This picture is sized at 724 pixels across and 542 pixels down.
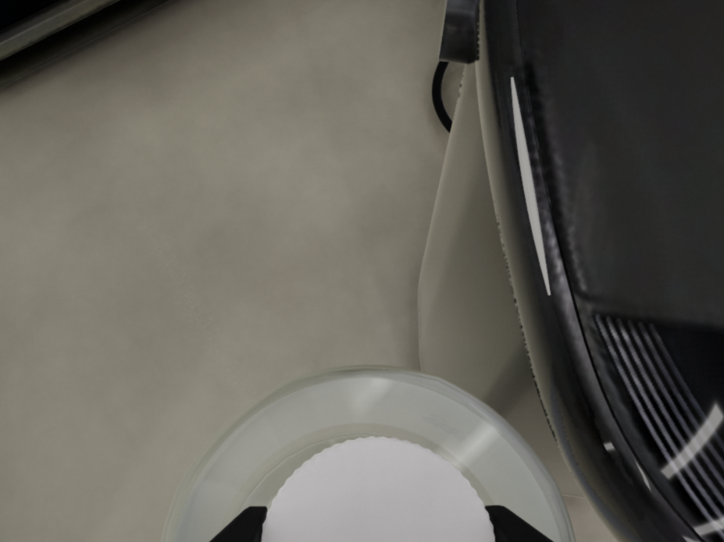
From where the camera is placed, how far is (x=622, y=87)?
164mm

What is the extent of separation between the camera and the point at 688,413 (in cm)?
14.3

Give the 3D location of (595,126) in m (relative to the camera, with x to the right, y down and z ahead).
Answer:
(0.052, -0.032, 0.164)

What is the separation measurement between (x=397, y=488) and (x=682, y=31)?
12.1 cm

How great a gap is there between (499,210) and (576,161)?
0.085ft

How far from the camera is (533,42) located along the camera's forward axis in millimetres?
178

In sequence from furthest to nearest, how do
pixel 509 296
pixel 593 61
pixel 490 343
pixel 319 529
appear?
pixel 490 343 → pixel 509 296 → pixel 593 61 → pixel 319 529

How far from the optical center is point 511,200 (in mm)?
173

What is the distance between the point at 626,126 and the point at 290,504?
0.111m

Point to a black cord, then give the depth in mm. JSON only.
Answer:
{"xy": [446, 121], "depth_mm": 478}

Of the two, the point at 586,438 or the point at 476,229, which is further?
the point at 476,229

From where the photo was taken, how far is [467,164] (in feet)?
0.816

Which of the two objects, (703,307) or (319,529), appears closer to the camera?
(319,529)

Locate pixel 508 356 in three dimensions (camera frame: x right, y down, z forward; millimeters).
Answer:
(42, 25, 213)

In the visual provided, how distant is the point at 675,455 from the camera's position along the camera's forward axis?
5.61 inches

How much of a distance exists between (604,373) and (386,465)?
0.068m

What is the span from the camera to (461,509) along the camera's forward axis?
98 mm

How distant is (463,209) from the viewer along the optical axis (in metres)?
0.258
